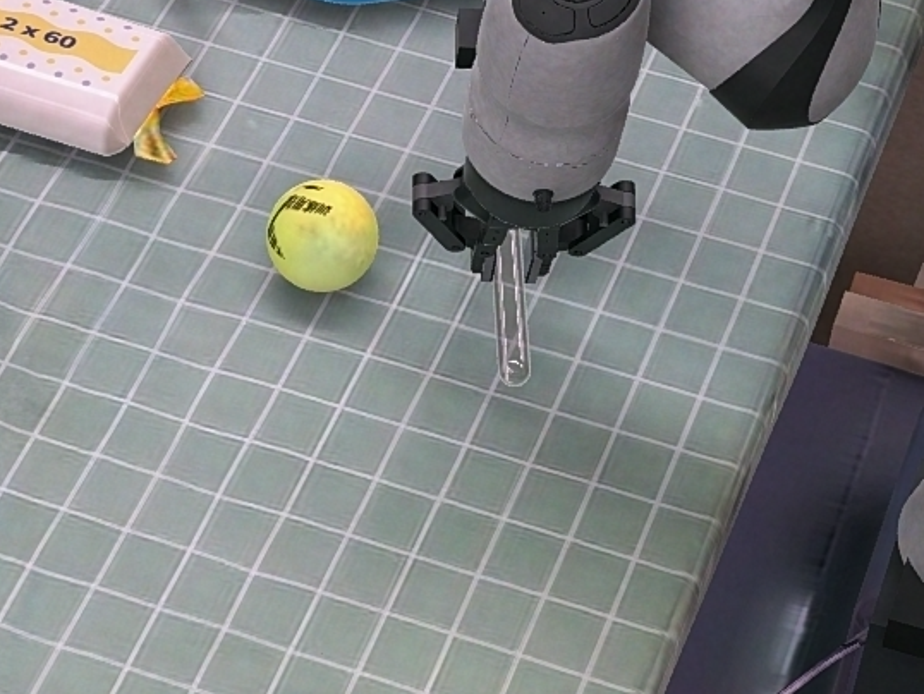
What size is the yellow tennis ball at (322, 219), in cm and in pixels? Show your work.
Physical span ≈ 6.6 cm
Opposite edges: (322, 180), (322, 291)
Span in pixels = 291 − 180 = 111 px
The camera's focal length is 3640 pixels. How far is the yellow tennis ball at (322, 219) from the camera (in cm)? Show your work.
Distance from the camera = focal length × physical span ÷ span in pixels = 3640 × 6.6 ÷ 111 = 216.4 cm
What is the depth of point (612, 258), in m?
2.225
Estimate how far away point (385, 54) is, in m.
2.356
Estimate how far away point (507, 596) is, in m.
2.007
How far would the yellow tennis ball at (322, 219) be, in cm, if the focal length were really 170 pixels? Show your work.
Distance from the camera = focal length × physical span ÷ span in pixels = 170 × 6.6 ÷ 111 = 10.1 cm
